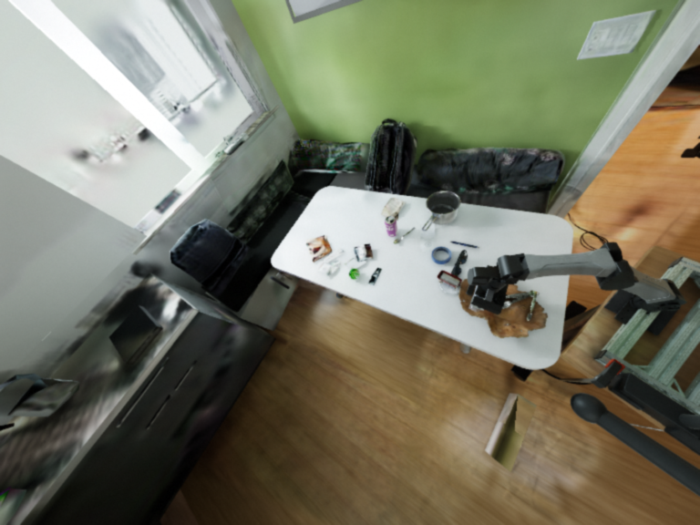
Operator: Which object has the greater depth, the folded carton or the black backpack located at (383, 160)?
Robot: The black backpack
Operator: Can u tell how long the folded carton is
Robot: 1.2 ft
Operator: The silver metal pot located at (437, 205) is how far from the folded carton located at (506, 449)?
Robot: 4.4 ft
